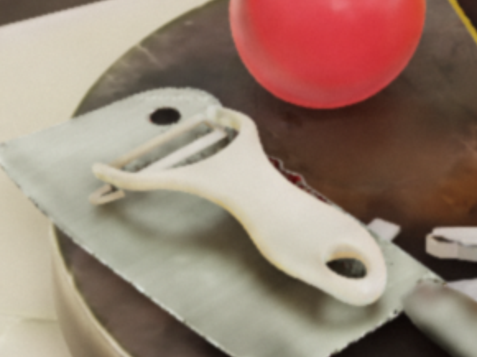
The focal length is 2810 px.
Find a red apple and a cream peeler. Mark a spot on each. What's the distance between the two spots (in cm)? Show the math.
Red apple: at (333, 37), depth ≈ 103.8 cm
Cream peeler: at (249, 183), depth ≈ 100.9 cm
Difference across the image ≈ 6.2 cm
Depth difference = 103.8 - 100.9 = 2.9 cm
Total distance = √(difference across the image² + depth difference²) = √(6.2² + 2.9²) = 6.8 cm
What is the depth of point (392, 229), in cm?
102.2
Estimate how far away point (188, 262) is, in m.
1.003
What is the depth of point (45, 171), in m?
1.047
